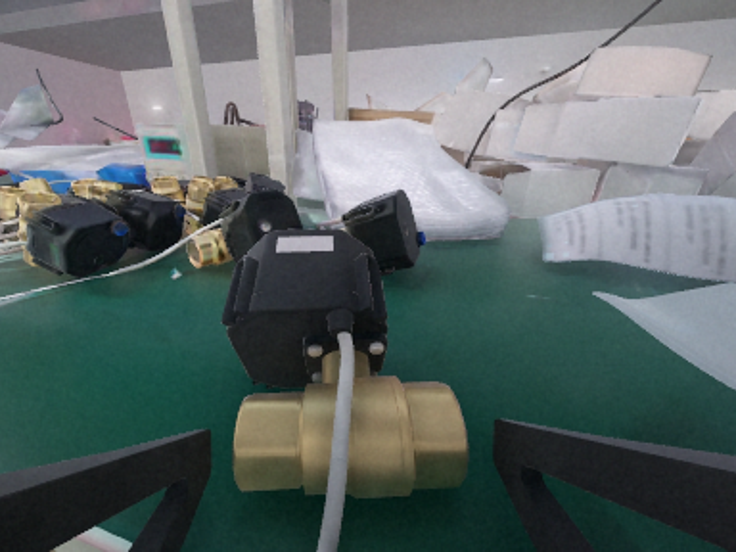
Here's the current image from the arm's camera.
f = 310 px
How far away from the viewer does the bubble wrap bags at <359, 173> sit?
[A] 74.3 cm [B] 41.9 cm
B
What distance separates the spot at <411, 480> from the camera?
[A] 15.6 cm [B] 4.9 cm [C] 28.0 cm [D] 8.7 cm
D
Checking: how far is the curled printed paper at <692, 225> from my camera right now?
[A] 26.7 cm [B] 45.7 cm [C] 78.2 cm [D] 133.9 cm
A
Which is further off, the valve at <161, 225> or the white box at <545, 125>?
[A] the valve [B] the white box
B
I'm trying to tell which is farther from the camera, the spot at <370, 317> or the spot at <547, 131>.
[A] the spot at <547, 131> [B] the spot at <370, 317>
A
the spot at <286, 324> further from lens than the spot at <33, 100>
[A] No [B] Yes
A
